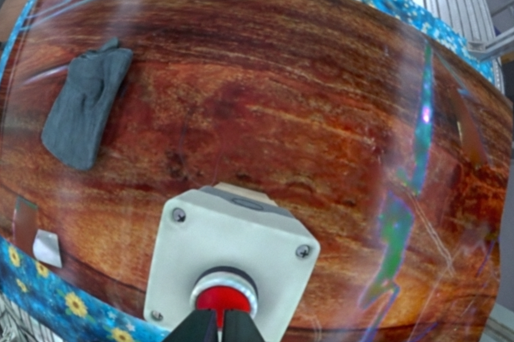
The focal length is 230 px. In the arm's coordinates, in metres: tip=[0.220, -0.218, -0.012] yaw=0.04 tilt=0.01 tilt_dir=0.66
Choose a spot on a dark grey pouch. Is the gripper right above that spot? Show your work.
Dark grey pouch: pixel (88, 71)
Where the gripper would land: (226, 301)
Offset right in the picture ~ -0.225 m
Offset up in the picture ~ 0.196 m
Picture right, in the arm's axes = (cos(yaw), sin(yaw)) = (cos(0.04), sin(0.04)) = (0.999, 0.040)
Picture up, in the arm's axes = (-sin(yaw), cos(yaw)) = (-0.040, 0.999)
Move = offset right * picture right + offset up * picture up = -0.225 * (0.999, 0.040) + 0.196 * (-0.040, 0.999) = (-0.233, 0.187) m
New position = tip + move = (0.220, -0.218) + (-0.233, 0.187) = (-0.013, -0.031) m
Length of the move = sqrt((-0.233)**2 + 0.187**2) = 0.299 m
Lined up (within 0.02 m)? 0.299 >= 0.02, so no
